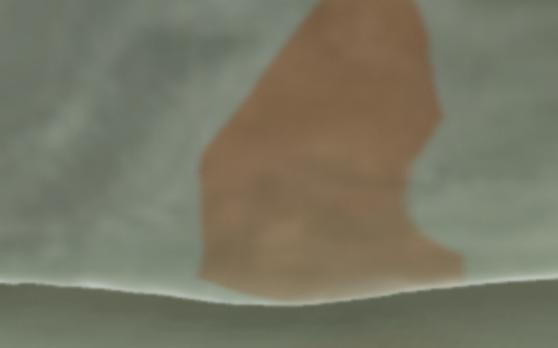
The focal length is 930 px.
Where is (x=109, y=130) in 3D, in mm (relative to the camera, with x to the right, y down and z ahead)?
(-40, -10, 217)

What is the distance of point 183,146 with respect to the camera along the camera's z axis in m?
0.211

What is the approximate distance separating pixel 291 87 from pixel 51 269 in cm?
7.6

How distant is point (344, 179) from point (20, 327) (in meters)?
0.101

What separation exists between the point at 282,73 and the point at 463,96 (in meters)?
0.039

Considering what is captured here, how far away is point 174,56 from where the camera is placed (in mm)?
210

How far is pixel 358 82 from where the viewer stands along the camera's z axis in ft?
0.683

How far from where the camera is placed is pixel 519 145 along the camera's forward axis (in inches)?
8.25

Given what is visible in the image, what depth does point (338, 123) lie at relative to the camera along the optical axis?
0.209 meters

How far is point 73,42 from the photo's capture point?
21.9cm

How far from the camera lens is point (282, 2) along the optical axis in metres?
0.208

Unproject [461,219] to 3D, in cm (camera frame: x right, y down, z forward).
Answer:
(4.1, 1.0, 21.6)

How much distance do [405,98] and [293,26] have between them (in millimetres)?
29

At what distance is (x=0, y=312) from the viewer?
0.254 metres

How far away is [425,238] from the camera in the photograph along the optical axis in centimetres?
21.9

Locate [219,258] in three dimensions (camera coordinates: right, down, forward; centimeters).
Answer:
(-1.4, 2.0, 21.9)

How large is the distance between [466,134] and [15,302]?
13.5 cm
